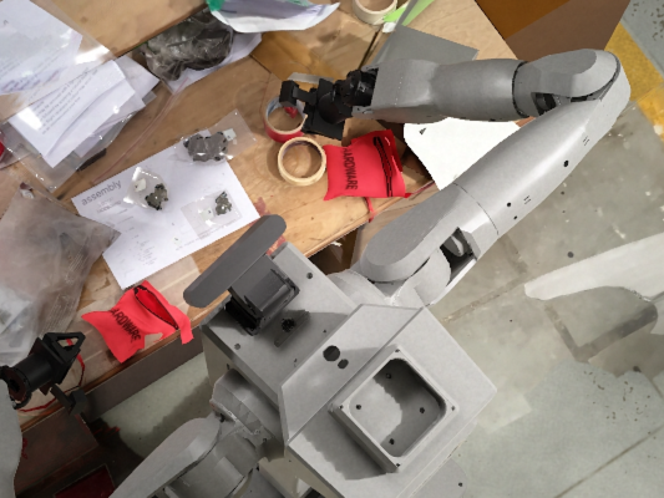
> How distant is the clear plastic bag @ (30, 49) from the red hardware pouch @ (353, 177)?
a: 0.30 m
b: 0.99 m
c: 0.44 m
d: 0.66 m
d
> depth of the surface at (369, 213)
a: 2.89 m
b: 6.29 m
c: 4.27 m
a
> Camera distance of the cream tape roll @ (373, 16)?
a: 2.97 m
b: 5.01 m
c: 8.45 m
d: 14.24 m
a
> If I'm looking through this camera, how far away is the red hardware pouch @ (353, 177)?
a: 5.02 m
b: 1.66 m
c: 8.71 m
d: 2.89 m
d
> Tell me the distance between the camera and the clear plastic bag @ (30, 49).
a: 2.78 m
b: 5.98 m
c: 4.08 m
a
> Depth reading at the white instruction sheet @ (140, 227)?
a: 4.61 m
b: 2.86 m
b
